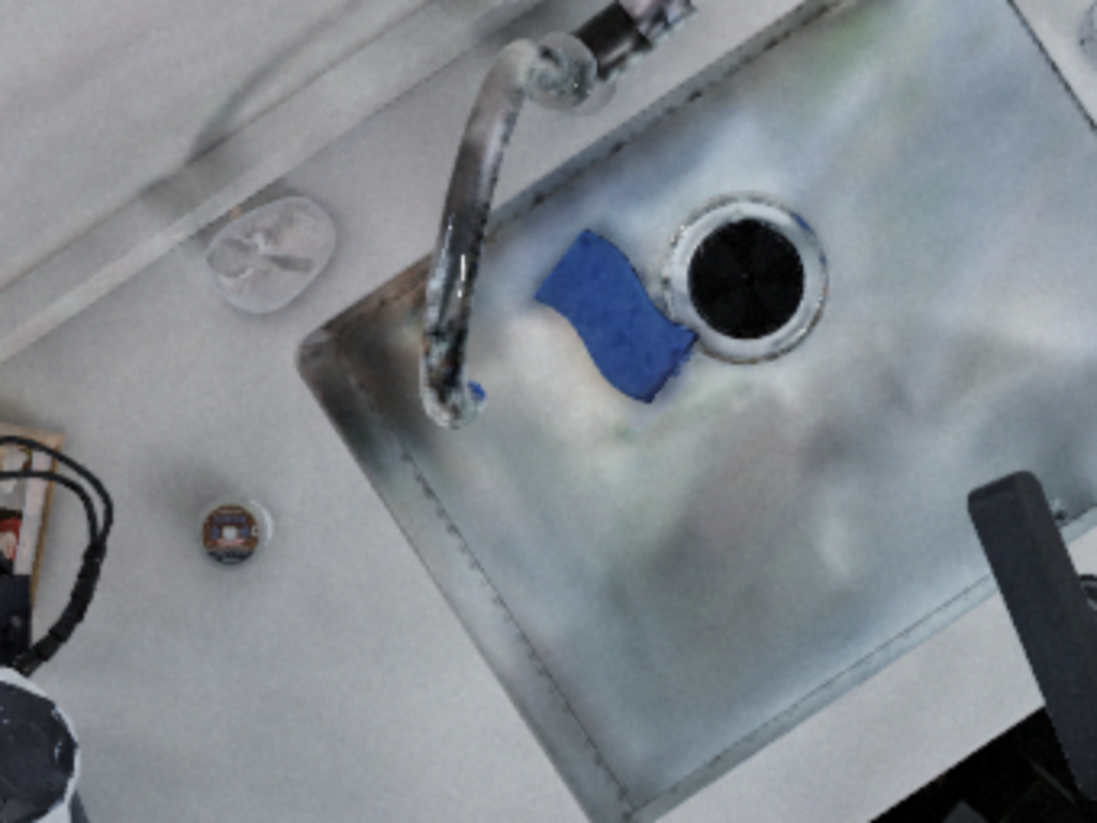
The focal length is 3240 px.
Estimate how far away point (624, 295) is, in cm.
238.1
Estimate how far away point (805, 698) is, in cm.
237.3
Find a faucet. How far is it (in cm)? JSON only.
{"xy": [608, 43], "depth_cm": 215.5}
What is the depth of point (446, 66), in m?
2.247
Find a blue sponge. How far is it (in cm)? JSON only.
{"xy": [640, 356], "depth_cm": 237.9}
